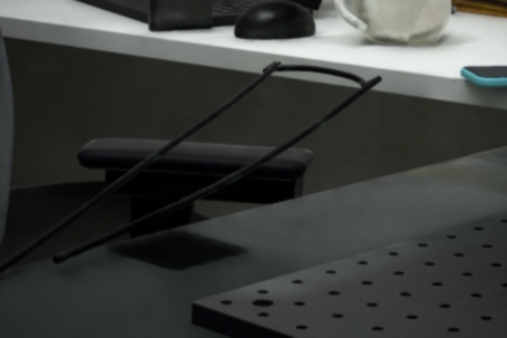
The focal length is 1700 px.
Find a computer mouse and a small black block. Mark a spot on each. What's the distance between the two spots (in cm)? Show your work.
Computer mouse: pixel (254, 18), depth ≈ 195.9 cm
Small black block: pixel (166, 11), depth ≈ 199.8 cm
Gap across the image ≈ 10.5 cm
Depth gap = 199.8 − 195.9 = 3.9 cm
Distance = √(gap across the image² + depth gap²) = √(10.5² + 3.9²) = 11.2 cm
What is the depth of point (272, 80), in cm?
287.6
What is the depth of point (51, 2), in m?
2.226
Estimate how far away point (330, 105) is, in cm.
281.3
